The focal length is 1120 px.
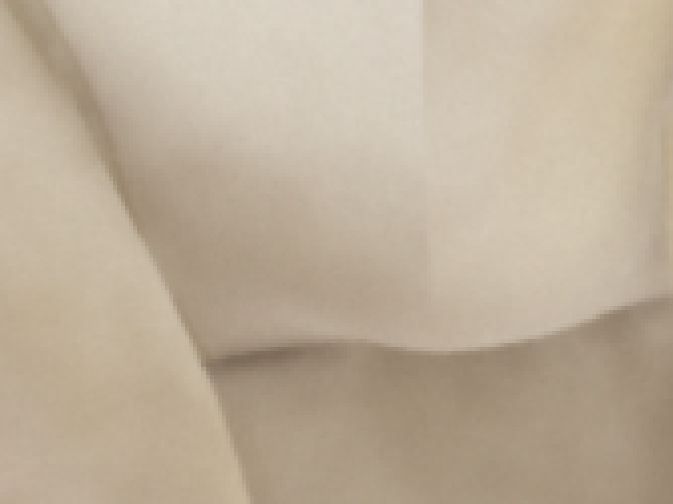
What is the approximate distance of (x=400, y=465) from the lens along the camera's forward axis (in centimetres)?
29.6

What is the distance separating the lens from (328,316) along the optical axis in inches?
10.05

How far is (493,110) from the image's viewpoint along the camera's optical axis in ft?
0.56

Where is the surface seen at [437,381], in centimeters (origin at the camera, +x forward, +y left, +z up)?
(30.9, -2.8, -3.6)

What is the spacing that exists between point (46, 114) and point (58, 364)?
0.192 feet

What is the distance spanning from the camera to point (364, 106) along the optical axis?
17.0cm

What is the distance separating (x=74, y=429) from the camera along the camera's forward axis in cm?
13.3

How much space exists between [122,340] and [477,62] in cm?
6.5

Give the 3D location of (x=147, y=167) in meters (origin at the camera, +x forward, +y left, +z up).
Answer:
(0.228, 0.038, 0.017)

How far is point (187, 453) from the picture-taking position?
15.5 cm

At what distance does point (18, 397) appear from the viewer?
5.20 inches

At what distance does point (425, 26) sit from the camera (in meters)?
0.15

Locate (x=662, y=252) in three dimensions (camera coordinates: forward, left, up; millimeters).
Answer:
(270, -80, 0)

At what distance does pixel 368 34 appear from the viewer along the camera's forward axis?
6.12 inches
